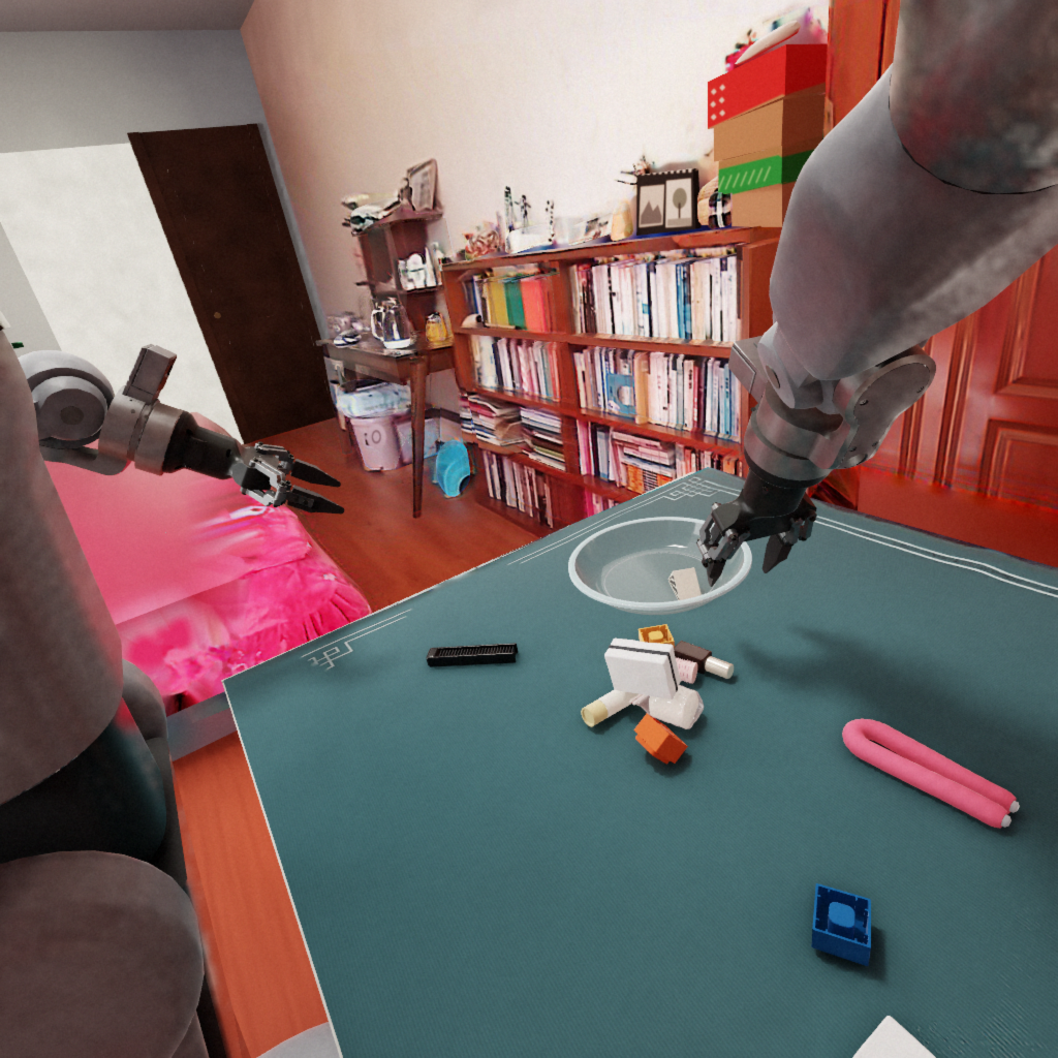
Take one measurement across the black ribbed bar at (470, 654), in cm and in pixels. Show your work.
True size: about 10.7 cm
Edge pixels: (425, 657), (518, 652)
Size in pixels = sqrt((518 - 425)^2 + (657 - 652)^2) = 93 px
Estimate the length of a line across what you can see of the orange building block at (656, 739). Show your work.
True size: about 4.4 cm
Edge pixels: (637, 724), (679, 756)
Size in pixels = sqrt((679 - 637)^2 + (756 - 724)^2) = 53 px
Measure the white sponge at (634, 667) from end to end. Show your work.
True size: about 6.6 cm
Edge pixels: (606, 664), (678, 672)
Size in pixels = sqrt((678 - 606)^2 + (672 - 664)^2) = 72 px
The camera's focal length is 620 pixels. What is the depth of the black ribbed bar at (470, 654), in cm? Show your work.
Distance = focal length * true size / size in pixels = 620 * 10.7 / 93 = 71.3 cm
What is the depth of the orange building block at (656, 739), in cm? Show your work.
Distance = focal length * true size / size in pixels = 620 * 4.4 / 53 = 51.5 cm
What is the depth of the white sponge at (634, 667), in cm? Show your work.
Distance = focal length * true size / size in pixels = 620 * 6.6 / 72 = 56.8 cm
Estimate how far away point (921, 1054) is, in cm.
32.2
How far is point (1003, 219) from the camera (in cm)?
19.5
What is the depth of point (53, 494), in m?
0.33
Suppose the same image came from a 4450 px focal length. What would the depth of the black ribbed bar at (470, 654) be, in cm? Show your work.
Distance = focal length * true size / size in pixels = 4450 * 10.7 / 93 = 512.0 cm
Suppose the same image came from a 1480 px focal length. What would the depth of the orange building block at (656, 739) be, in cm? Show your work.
Distance = focal length * true size / size in pixels = 1480 * 4.4 / 53 = 122.9 cm
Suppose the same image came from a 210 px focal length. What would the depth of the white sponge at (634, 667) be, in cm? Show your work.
Distance = focal length * true size / size in pixels = 210 * 6.6 / 72 = 19.2 cm
